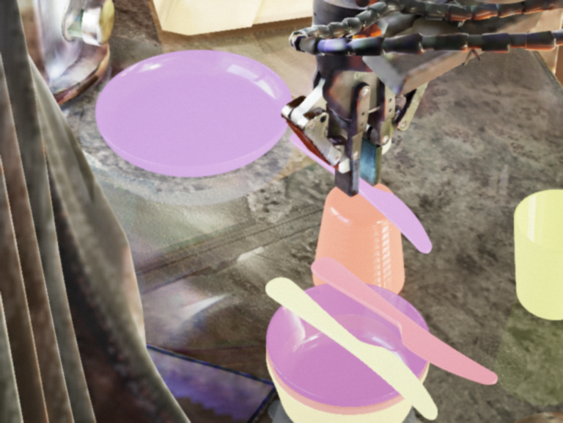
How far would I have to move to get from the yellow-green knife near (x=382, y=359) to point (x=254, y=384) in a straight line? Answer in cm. 12.0
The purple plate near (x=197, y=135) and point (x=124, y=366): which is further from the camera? purple plate near (x=197, y=135)
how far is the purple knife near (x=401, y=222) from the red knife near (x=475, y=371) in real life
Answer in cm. 13.1
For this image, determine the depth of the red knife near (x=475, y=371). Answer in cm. 96.8
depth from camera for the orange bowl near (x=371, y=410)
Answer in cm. 96.3
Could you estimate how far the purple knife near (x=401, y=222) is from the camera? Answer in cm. 103.0
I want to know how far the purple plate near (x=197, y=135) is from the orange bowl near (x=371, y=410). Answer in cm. 41.2
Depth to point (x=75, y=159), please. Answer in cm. 88.7
